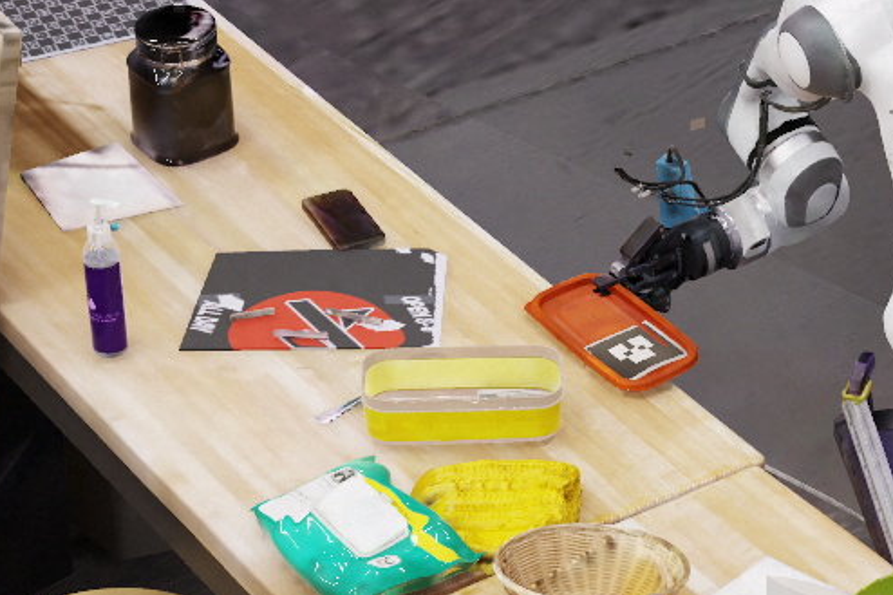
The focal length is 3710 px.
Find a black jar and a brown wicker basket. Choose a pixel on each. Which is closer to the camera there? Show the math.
Black jar: pixel (196, 102), depth: about 483.6 cm
Brown wicker basket: pixel (595, 568), depth: about 405.5 cm
Compare the depths: 405.5 < 483.6
Answer: brown wicker basket
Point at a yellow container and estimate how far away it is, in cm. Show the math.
Location: (414, 391)
Opposite edges: (361, 395), (563, 395)
Size in pixels = 563 - 361 = 202 px
Actual size: about 23.3 cm
Depth = focal length * actual size / size in pixels = 3710 * 23.3 / 202 = 427.9 cm
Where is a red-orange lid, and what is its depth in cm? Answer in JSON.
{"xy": [606, 322], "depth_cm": 450.1}
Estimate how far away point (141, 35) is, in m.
4.811
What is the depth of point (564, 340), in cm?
446.6
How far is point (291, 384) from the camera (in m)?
4.448
